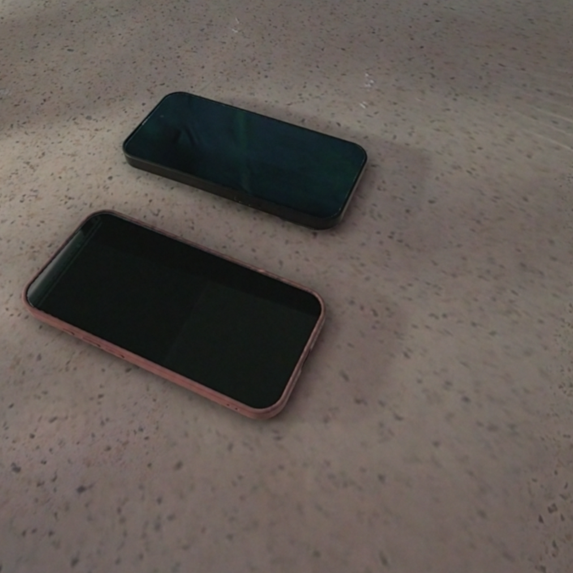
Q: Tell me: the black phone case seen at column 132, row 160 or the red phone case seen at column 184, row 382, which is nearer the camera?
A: The red phone case, by the look of it.
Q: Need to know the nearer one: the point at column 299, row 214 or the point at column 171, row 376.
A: The point at column 171, row 376, by the look of it.
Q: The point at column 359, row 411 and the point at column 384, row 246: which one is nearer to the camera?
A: It looks like the point at column 359, row 411 is nearer.
